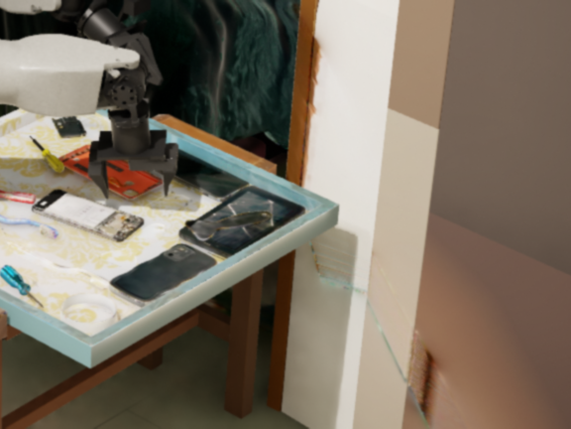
Question: what depth is the blue handled screwdriver at 12,274 at
Answer: 10 feet.

Question: Give me the depth of the black tablet at 224,246.
Answer: The black tablet at 224,246 sits about 11 feet away.

Question: Would you say the surface at 72,26 or the surface at 131,142 is farther from the camera?
Answer: My answer is the surface at 72,26.

